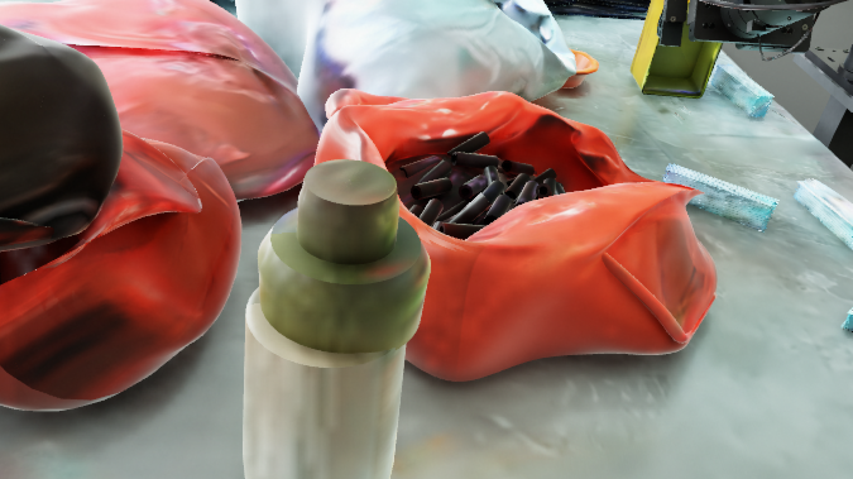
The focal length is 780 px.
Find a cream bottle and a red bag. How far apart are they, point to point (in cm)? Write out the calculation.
Cream bottle: at (344, 448), depth ≈ 34.0 cm
Red bag: at (92, 288), depth ≈ 40.7 cm
Offset in the image plane ≈ 15.0 cm
Depth offset = 40.7 - 34.0 = 6.7 cm
Distance = √(offset in the image plane² + depth offset²) = √(15.0² + 6.7²) = 16.4 cm
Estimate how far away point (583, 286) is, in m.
0.481
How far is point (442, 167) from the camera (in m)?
0.557
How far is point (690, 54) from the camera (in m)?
0.950
